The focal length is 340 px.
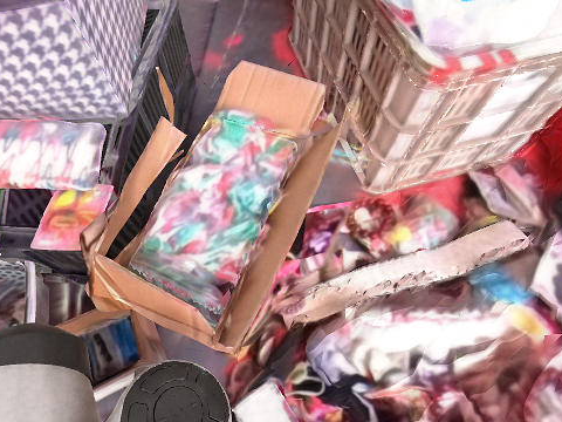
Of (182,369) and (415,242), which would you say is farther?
(415,242)

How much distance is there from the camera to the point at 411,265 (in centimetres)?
54.6

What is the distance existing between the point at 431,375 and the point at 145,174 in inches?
16.79

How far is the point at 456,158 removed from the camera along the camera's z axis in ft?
2.137

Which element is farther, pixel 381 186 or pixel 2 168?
pixel 381 186

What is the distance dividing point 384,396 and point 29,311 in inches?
18.81

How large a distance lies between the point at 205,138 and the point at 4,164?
0.772 ft

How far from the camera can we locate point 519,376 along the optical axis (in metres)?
0.402

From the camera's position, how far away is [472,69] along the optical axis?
403 millimetres

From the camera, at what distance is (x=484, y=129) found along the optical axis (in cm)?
58.1

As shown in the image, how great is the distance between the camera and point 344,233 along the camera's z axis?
1.969ft

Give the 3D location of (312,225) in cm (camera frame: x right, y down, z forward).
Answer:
(5.4, 2.6, 60.0)

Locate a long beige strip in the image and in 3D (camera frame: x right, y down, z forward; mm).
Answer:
(334, 301), at (81, 139, 528)

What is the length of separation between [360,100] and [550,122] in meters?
0.334

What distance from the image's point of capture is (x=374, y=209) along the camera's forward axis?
630mm

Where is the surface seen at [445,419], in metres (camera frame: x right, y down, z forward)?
(0.199, 0.252, 0.422)

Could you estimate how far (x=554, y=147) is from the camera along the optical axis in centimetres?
64.2

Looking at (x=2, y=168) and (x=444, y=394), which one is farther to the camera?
(x=444, y=394)
